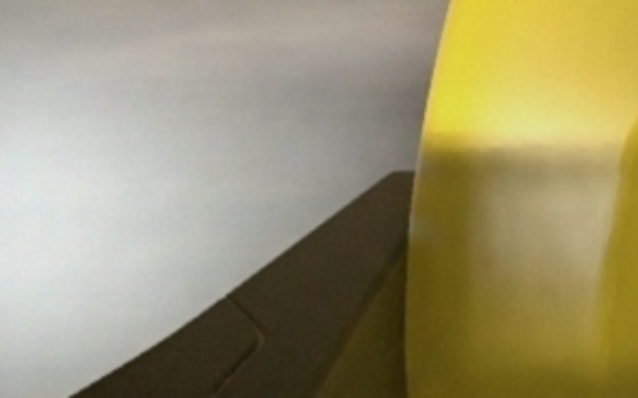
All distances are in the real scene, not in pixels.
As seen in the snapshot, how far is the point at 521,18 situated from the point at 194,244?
0.256ft

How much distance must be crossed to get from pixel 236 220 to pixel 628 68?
0.079 metres

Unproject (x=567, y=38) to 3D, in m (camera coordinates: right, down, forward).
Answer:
(0.019, -0.012, 0.079)

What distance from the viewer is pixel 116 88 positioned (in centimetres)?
14.9

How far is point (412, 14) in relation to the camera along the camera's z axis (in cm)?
14.0

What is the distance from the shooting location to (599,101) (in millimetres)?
78

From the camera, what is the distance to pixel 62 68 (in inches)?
5.89

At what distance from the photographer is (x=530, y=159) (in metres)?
0.081

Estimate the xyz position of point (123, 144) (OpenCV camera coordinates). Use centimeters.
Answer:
(-2.6, -0.7, 14.9)

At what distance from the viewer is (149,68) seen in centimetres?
14.7

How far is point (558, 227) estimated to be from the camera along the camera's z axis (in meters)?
0.080

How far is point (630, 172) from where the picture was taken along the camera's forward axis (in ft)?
0.255

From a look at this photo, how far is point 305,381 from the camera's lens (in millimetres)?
66

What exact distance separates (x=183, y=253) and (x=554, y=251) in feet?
0.254

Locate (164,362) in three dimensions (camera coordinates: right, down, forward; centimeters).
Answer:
(-0.9, 1.0, 7.0)

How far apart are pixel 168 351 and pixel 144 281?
0.080m
